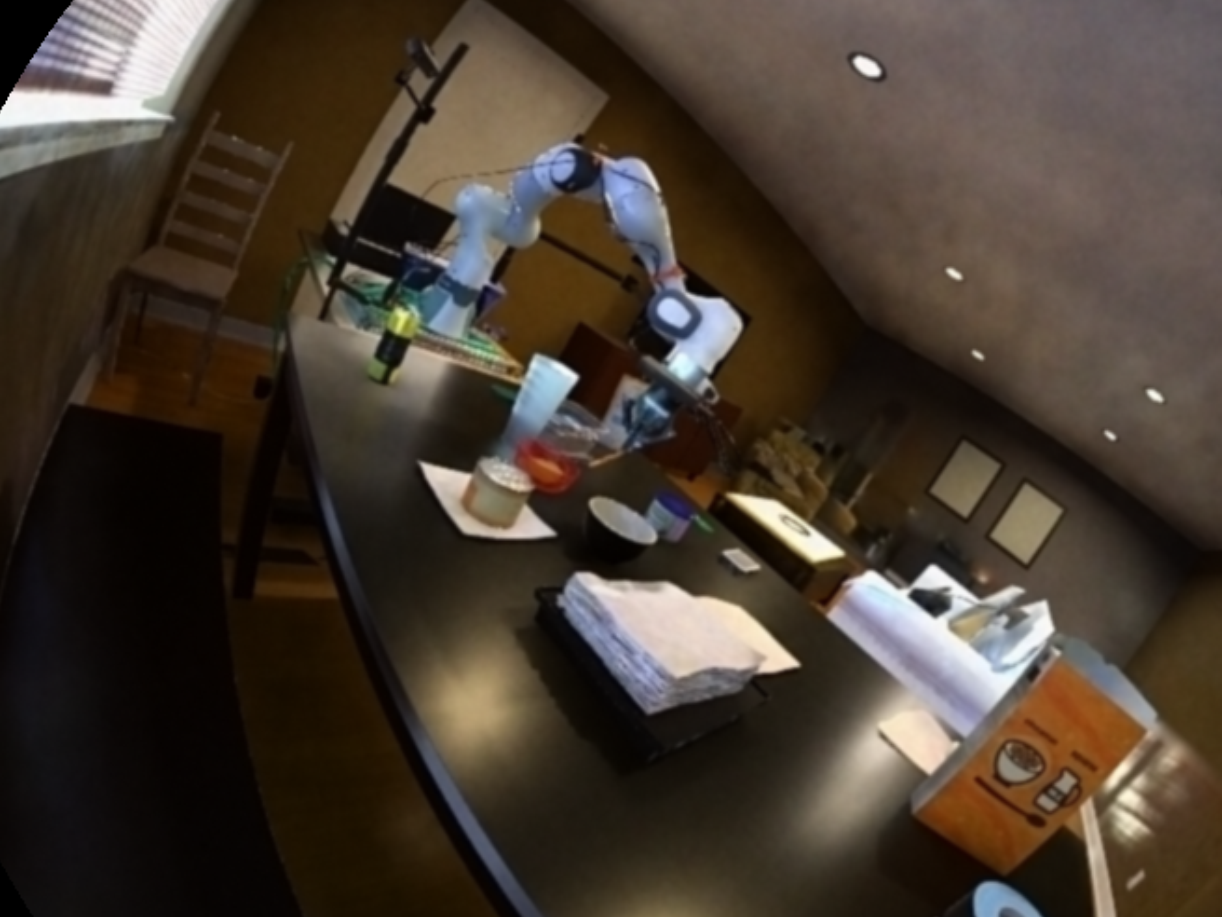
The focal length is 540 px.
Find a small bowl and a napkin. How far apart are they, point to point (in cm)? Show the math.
Small bowl: at (604, 532), depth ~ 75.5 cm
Napkin: at (915, 733), depth ~ 83.3 cm
Difference in the image plane ~ 63.5 cm
Depth difference = 83.3 - 75.5 = 7.8 cm
Total distance = sqrt(difference in the image plane**2 + depth difference**2) = sqrt(63.5**2 + 7.8**2) = 64.0 cm
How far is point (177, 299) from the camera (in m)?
1.215
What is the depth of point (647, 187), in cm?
97.4
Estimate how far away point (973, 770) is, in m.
0.569
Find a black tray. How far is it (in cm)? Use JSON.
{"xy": [641, 724], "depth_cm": 45.8}
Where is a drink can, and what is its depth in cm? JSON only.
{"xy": [395, 334], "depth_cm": 82.9}
